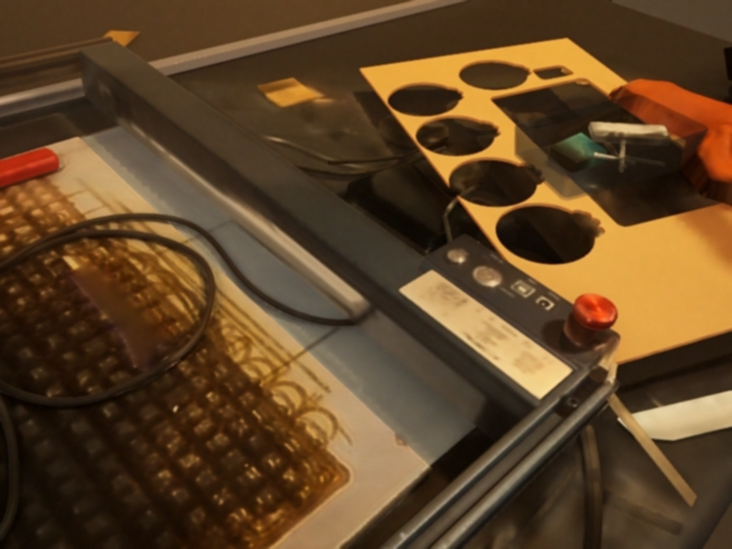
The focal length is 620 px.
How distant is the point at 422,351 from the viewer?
368 millimetres

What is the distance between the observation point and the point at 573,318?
33.8cm

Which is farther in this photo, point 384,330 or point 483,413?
point 384,330

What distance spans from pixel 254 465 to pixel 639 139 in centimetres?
39.0

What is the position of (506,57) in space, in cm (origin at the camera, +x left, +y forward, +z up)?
(-15.5, 68.7, 23.9)

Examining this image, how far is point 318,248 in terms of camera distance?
40.8 centimetres

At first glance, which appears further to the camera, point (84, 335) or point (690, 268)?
point (690, 268)

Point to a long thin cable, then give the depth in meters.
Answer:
(45,242), 0.445 meters

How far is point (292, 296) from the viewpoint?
43.5 cm

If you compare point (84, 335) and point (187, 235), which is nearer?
point (84, 335)

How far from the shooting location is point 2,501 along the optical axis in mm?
306

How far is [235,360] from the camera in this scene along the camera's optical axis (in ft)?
1.26

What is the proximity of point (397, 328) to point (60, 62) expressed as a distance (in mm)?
431

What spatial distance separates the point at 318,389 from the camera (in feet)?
1.23

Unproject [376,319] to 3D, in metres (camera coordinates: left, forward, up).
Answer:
(-0.006, 0.392, -0.028)

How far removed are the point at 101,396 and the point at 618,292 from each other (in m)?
0.33

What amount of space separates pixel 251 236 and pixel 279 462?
20.1 centimetres

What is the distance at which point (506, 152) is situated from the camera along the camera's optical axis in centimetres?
54.4

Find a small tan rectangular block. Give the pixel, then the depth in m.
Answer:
(275,91), 0.670 m
